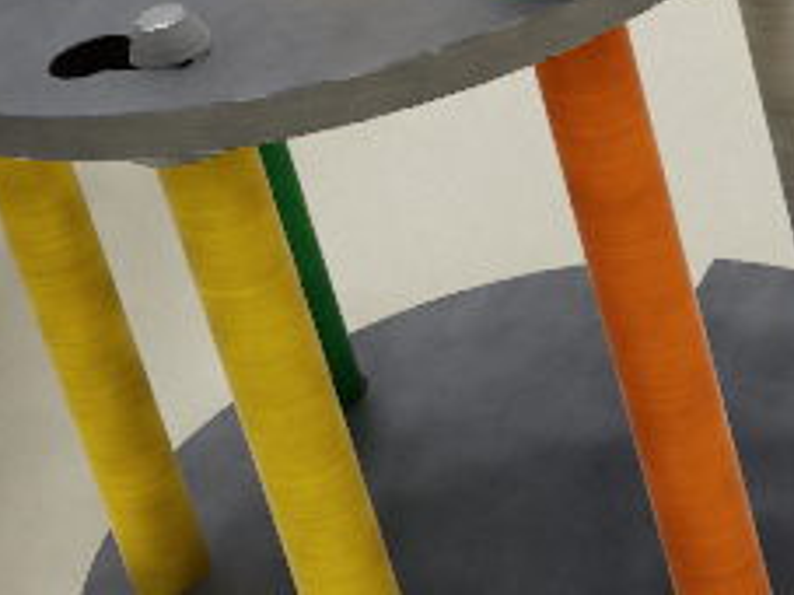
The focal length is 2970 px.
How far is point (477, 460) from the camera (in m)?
0.444
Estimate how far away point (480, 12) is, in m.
0.333
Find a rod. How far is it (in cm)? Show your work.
Location: (606, 124)
Endpoints: (605, 332), (698, 309)
Size in pixels = √((698 − 605)² + (332 − 309)²) = 96 px
True size ≈ 1.2 cm
Depth = focal length × true size / size in pixels = 2970 × 1.2 / 96 = 37.1 cm
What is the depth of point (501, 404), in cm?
45.6
